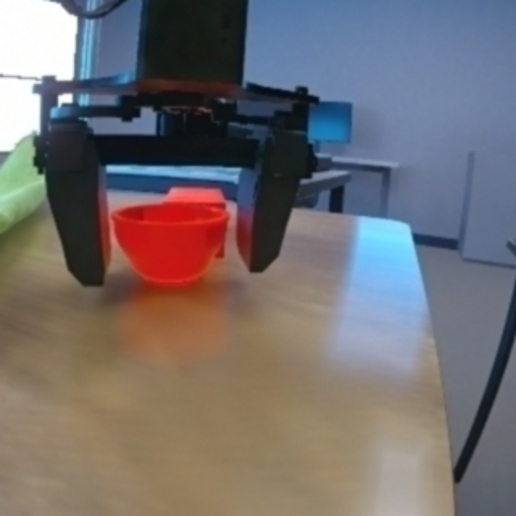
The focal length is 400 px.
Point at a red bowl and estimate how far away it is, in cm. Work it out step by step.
Location: (165, 244)
Opposite edges: (119, 244), (222, 244)
Span in the image = 222 - 119 = 103 px
Real span ~ 3.8 cm
Depth = focal length * real span / span in the image = 400 * 3.8 / 103 = 14.8 cm
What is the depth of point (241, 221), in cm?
15.3
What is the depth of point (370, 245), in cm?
23.4
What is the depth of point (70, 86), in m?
0.109
